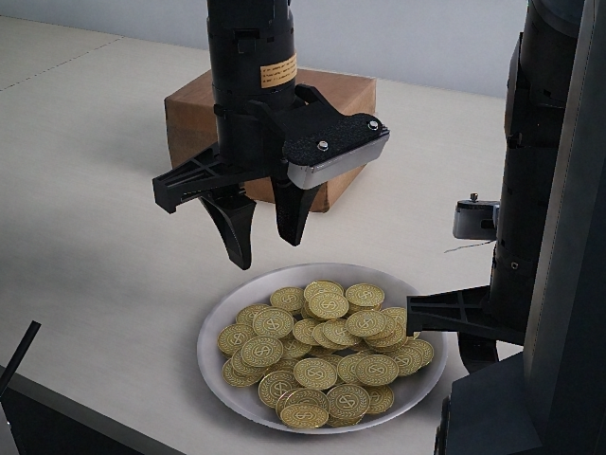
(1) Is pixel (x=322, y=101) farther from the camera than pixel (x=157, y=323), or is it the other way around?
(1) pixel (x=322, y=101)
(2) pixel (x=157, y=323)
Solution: 2
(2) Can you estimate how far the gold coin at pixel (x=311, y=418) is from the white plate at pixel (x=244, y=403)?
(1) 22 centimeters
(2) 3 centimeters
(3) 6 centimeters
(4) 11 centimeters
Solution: 3
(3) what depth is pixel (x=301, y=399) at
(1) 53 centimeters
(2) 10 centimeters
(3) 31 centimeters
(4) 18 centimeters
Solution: 1
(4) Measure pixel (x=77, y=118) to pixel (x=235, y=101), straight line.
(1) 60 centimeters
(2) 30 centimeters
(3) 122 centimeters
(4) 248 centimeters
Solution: 1
